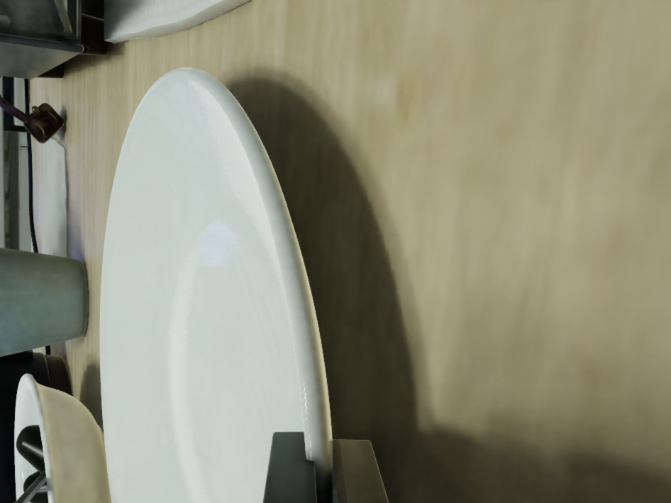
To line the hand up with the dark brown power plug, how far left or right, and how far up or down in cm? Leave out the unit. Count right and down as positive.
(-20.3, -13.8)

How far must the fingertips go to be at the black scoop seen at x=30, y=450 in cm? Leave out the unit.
27.8

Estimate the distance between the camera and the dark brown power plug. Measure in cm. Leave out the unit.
44.8

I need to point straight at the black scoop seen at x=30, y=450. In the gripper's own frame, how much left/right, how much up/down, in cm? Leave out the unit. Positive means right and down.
(-15.7, 6.8)

